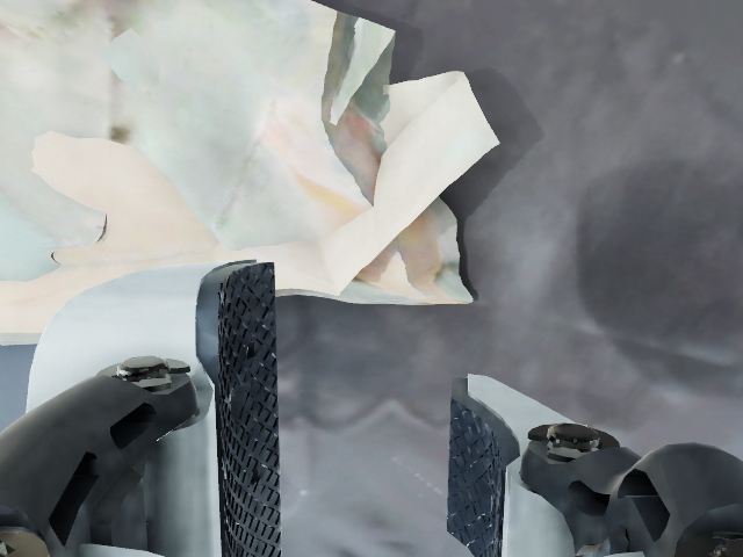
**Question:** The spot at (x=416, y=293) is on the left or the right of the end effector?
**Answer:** Right for the spot at (x=416, y=293).

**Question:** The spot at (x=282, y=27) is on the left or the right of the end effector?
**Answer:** Left for the spot at (x=282, y=27).

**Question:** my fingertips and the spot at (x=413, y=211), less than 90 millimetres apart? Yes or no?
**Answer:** yes

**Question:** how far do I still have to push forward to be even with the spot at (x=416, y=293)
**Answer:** 39 millimetres from the fingertips.

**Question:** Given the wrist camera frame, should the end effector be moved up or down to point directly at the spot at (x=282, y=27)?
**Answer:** Looks like up.

